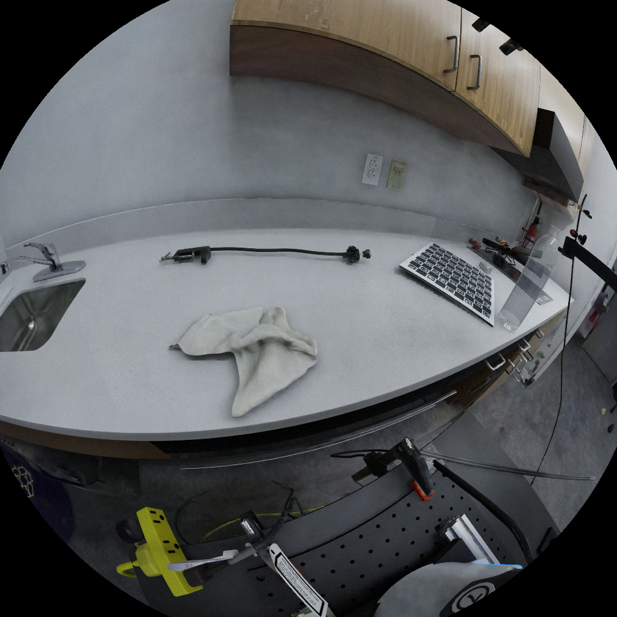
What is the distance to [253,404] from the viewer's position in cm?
23.5

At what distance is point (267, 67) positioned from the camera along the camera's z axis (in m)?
0.348

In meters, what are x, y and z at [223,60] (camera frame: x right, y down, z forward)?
(-0.234, -0.685, 0.346)

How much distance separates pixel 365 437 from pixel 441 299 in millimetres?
866

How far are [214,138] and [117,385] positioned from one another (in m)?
0.648

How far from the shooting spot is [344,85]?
17.62 inches

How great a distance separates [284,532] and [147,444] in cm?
24.3

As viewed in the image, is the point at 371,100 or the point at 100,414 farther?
the point at 371,100

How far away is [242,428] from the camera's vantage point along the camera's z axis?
238mm

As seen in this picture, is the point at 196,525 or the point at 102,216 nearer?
the point at 102,216

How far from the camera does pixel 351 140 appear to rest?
61.4cm

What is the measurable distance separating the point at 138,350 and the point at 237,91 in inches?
27.07

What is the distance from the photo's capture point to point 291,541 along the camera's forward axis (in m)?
0.172

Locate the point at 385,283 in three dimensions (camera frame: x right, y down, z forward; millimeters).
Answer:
(184, -60, 532)

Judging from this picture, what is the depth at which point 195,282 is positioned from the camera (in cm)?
44.2

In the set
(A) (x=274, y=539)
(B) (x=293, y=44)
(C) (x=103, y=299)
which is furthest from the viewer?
(C) (x=103, y=299)

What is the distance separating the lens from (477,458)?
0.844 feet

